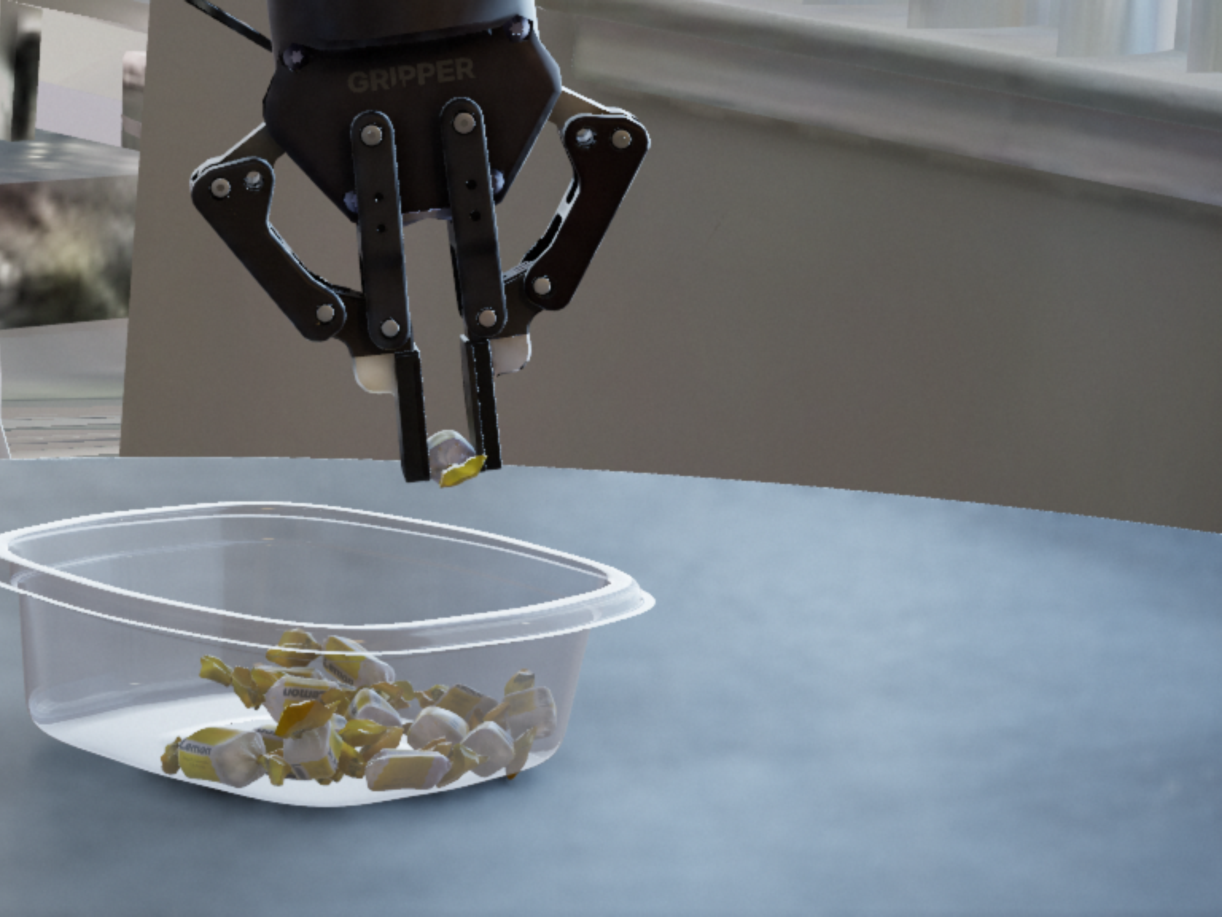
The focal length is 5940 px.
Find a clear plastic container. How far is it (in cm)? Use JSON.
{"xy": [357, 613], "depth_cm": 179.8}
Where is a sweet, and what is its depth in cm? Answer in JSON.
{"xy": [454, 459], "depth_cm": 169.0}
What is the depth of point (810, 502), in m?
2.187
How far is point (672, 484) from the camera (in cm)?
219.9
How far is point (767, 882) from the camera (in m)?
1.625
